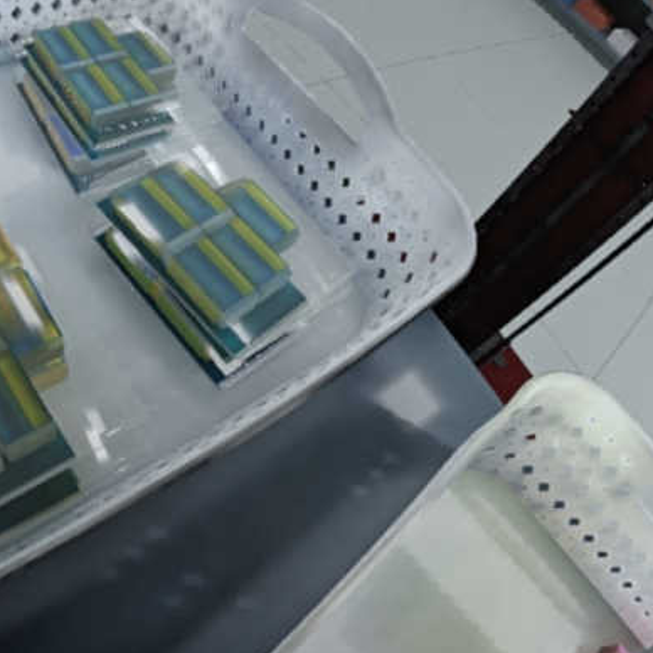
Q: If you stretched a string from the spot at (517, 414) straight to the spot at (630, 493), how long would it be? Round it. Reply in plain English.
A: 3 inches
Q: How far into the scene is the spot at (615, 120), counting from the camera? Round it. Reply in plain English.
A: Looks like 27 inches.
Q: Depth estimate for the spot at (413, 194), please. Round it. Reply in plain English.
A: Looks like 11 inches.
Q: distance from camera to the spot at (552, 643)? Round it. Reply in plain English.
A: That's 10 inches.
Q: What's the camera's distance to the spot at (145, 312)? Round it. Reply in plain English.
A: Roughly 10 inches from the viewpoint.
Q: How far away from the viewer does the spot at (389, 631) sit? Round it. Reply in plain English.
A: 9 inches or so.
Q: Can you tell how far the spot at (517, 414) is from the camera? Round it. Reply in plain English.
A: 10 inches.
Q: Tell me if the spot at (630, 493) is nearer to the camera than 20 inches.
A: yes
